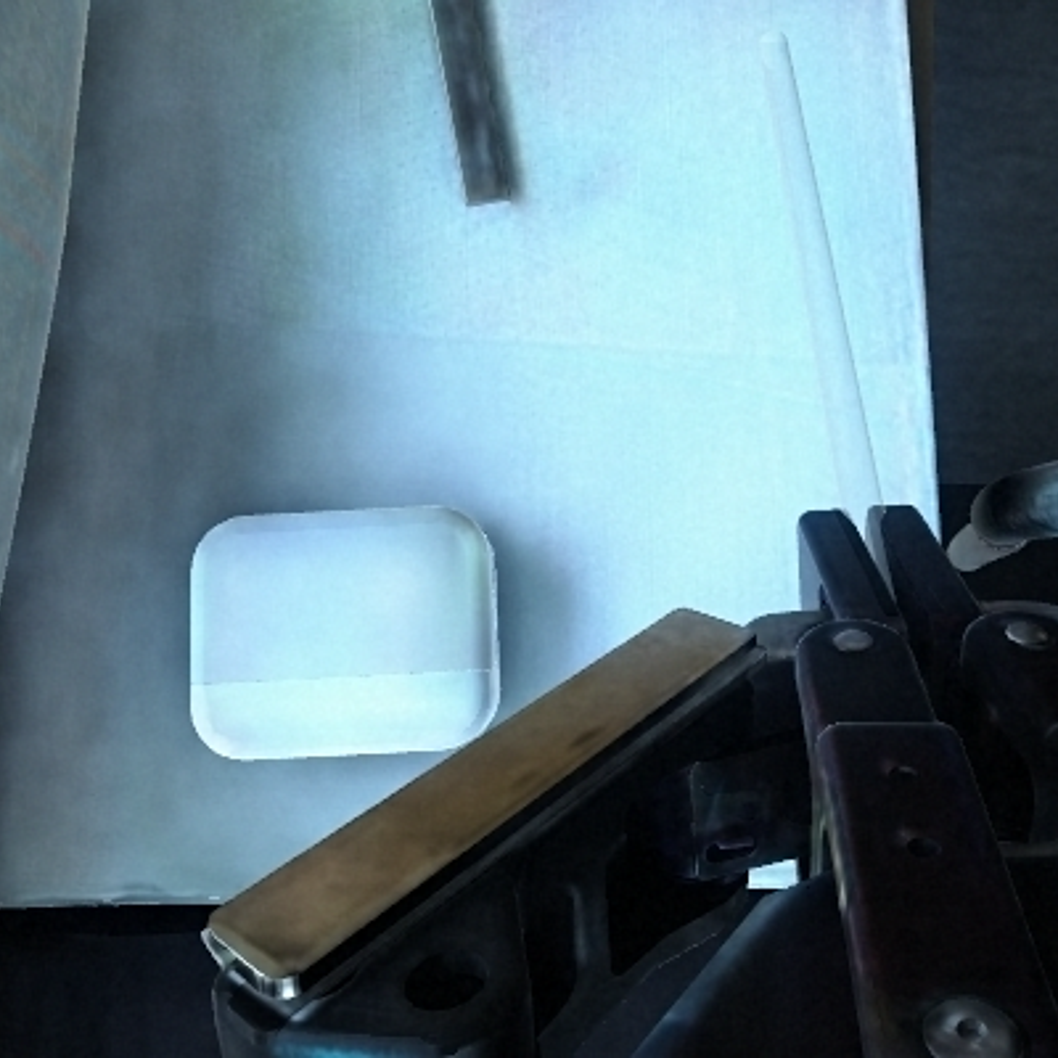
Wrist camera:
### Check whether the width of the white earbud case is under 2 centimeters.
No

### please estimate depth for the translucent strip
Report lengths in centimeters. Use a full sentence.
Along the camera's viewing axis, the translucent strip is 15.9 centimeters out.

